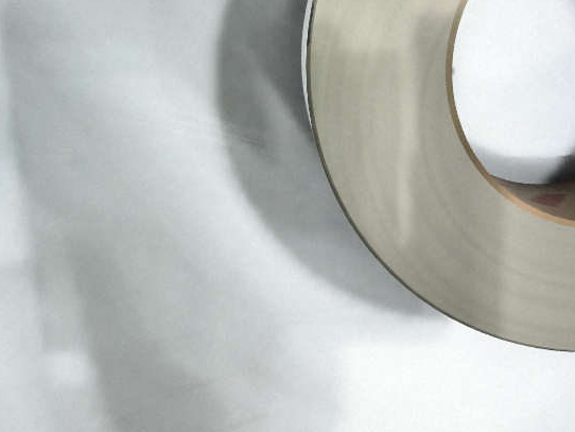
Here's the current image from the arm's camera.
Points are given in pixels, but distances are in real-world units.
[request] Checking: how far is the spot at (309, 414) from the spot at (338, 405)? Answer in a sentence.
[reply] The Euclidean distance from the spot at (309, 414) to the spot at (338, 405) measures 10 mm.
[request] Based on this photo, what's the distance between the spot at (543, 224) and the spot at (81, 385)? Answer in a sentence.
[reply] Measured point to point, the spot at (543, 224) and the spot at (81, 385) are 154 mm apart.
[request] How far away does the spot at (338, 405) sit from the point where this was shot? Answer in a sentence.
[reply] The spot at (338, 405) appears at a camera distance of 257 mm.
[request] Which is closer: the spot at (538, 96), the spot at (543, 224)? Answer in a sentence.
[reply] In the depth comparison of the spot at (538, 96) and the spot at (543, 224), the closer one is the spot at (543, 224).
[request] Need to know how much deeper the spot at (309, 414) is than the spot at (375, 253). Answer in a sentence.
[reply] Subtracting the depth of the spot at (375, 253) from that of the spot at (309, 414) gives 64 mm.
[request] What's the depth to the spot at (81, 385)? Answer in a sentence.
[reply] Along the camera's viewing axis, the spot at (81, 385) is 255 mm out.
[request] What's the z-distance of the spot at (66, 72) from the camera? Answer in a sentence.
[reply] Measured from the camera, the spot at (66, 72) is 231 mm away.
[request] Estimate how far the spot at (538, 96) lies from the spot at (66, 72) in the physical scene. Answer in a sentence.
[reply] The segment joining the spot at (66, 72) and the spot at (538, 96) has a length of 142 mm.
